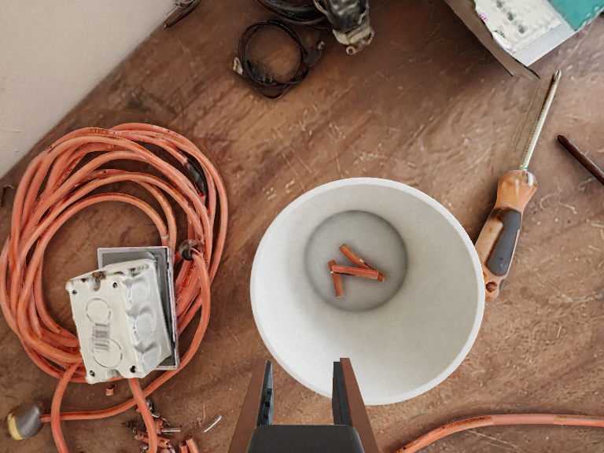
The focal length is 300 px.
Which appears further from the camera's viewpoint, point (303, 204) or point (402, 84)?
point (402, 84)

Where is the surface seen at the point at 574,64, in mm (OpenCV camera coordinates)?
(237, -141, 257)

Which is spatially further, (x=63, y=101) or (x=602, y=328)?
(x=63, y=101)

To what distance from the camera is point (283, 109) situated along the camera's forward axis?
0.295m

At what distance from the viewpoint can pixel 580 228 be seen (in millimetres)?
263

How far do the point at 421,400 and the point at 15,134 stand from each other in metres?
0.499

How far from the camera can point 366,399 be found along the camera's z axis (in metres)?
0.177

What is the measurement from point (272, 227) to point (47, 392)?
0.385 meters

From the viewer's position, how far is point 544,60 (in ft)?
0.854

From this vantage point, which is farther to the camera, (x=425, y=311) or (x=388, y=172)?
(x=388, y=172)

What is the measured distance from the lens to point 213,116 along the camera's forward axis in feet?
1.001

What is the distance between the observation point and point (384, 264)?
0.933ft

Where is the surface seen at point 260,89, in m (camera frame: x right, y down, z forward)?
(-0.041, -0.135, 0.291)

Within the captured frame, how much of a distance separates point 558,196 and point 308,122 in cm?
23.7

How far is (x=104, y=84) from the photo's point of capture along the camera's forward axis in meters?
0.320

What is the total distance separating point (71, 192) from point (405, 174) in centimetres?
36.2

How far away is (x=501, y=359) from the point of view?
10.94 inches
